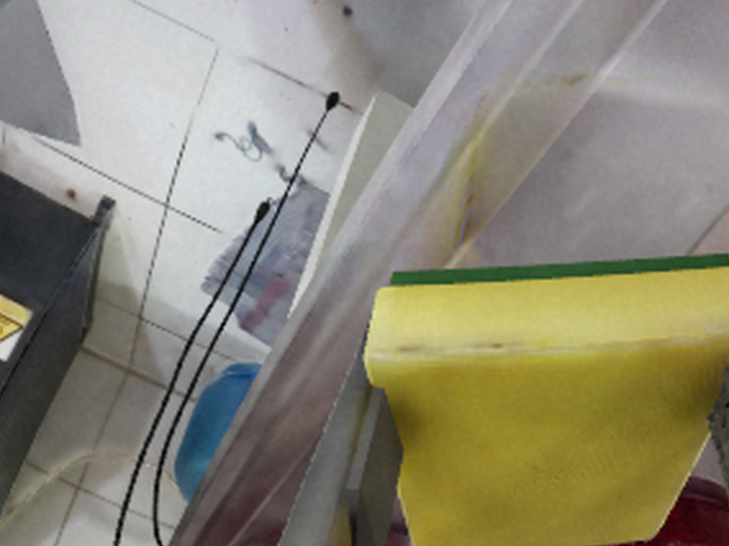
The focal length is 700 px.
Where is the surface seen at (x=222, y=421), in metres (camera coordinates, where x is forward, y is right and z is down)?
(1.641, -0.350, 0.356)

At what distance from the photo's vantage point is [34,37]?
124.0cm

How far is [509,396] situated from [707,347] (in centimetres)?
3.8

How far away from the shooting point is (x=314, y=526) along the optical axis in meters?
0.10

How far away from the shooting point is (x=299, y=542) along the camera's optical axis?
0.321 feet

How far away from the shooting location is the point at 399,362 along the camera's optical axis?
12.1 cm

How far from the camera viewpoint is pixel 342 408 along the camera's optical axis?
122mm

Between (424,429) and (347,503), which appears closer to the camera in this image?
(347,503)

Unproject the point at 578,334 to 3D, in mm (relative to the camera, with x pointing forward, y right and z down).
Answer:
(117, 37, 11)

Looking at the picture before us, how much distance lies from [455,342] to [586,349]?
0.075 feet

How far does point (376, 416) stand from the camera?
12.1cm

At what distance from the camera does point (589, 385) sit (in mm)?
125

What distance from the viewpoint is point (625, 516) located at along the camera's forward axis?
0.571ft

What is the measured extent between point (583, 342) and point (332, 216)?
0.83 m

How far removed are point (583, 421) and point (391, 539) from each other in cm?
25.3
